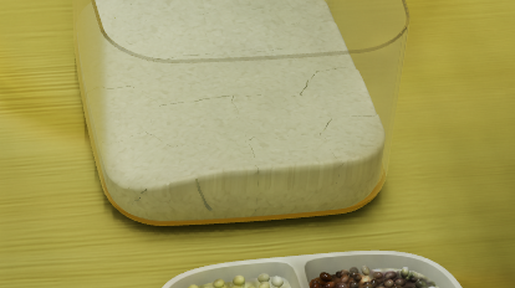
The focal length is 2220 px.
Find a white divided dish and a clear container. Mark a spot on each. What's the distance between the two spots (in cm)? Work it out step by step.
White divided dish: at (300, 273), depth ≈ 113.3 cm
Clear container: at (268, 129), depth ≈ 114.1 cm
Offset in the image plane ≈ 7.6 cm
Depth offset = 114.1 - 113.3 = 0.8 cm
Distance = sqrt(offset in the image plane^2 + depth offset^2) = sqrt(7.6^2 + 0.8^2) = 7.6 cm
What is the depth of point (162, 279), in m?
1.151
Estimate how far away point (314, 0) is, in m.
1.312
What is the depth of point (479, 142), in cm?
126.6
